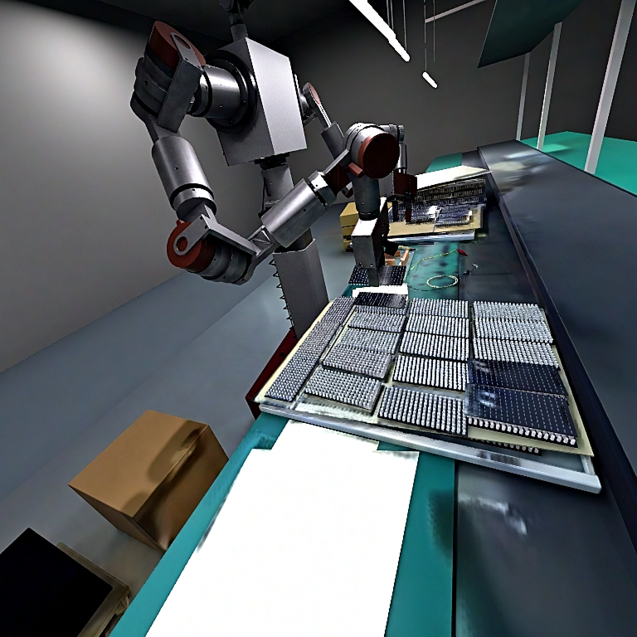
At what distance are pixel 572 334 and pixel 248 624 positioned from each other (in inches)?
27.43

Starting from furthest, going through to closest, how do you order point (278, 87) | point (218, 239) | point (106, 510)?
point (106, 510)
point (278, 87)
point (218, 239)

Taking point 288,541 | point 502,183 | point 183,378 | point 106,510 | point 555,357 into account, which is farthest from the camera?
point 183,378

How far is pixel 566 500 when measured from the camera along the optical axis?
370 millimetres

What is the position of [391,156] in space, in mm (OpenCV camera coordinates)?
(117, -258, 459)

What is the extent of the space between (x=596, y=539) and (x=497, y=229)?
3.945 feet

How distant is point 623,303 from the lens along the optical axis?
0.613 meters

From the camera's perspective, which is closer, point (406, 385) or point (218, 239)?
point (218, 239)

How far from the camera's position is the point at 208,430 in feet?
3.827

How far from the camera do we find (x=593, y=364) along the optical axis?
19.48 inches

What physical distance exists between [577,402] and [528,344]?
121mm

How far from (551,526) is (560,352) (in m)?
0.343

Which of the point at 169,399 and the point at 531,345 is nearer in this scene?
the point at 531,345

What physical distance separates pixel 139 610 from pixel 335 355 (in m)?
0.467

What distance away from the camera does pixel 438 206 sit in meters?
1.567

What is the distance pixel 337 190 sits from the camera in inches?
20.53

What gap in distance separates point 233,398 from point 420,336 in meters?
1.427

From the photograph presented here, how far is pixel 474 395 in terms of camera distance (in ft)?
1.526

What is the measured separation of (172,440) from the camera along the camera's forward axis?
1.130 metres

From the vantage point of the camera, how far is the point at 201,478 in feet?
3.747

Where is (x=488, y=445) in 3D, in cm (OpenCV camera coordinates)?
(25.7, 19.2, 43.6)

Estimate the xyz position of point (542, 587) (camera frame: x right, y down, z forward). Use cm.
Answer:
(24.0, 28.8, 30.9)

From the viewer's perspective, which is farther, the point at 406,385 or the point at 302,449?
the point at 406,385
